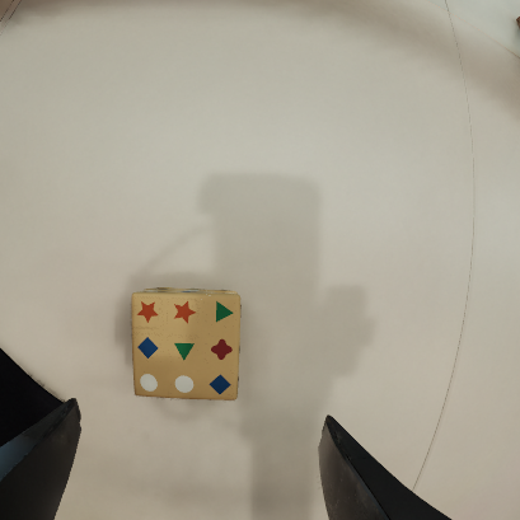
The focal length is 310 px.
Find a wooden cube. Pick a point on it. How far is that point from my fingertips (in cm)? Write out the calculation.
Where the fingertips would meet: at (195, 427), depth ≈ 10.4 cm
Wooden cube: at (177, 328), depth ≈ 15.8 cm
Forward = object depth − fingertip depth = 15.8 − 10.4 = 5.4 cm
Right of the fingertips ≈ -1.7 cm
Down from the fingertips ≈ -3.0 cm
Straight-line distance = √(forward² + right² + down²) = √(5.4² + (-1.7)² + (-3.0)²) = 6.4 cm
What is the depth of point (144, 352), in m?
0.159
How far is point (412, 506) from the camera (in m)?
0.058
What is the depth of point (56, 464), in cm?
7.9
